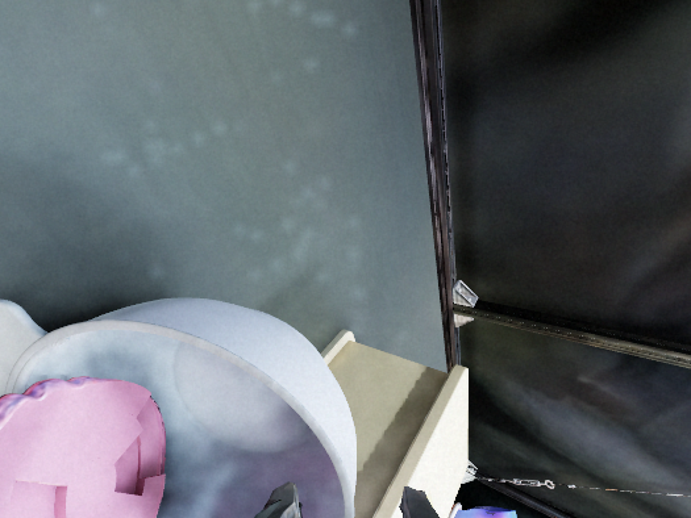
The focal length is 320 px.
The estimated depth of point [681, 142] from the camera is 24.8 cm.
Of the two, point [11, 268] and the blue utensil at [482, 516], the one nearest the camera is point [11, 268].
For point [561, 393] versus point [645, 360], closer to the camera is point [645, 360].
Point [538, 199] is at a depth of 32.9 cm.
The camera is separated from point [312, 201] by 22.7 cm.
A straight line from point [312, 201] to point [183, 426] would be 15.5 cm long.
